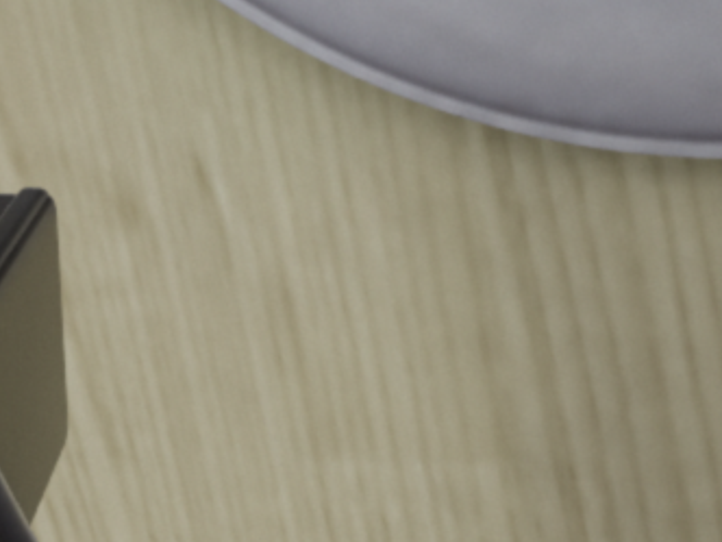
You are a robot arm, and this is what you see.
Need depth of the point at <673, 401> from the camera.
Approximately 0.323 m.
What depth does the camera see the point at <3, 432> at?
Approximately 0.134 m.
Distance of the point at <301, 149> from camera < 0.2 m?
No.
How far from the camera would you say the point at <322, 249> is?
Approximately 0.331 m.
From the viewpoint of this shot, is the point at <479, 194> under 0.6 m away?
Yes.
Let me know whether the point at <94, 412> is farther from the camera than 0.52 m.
No.
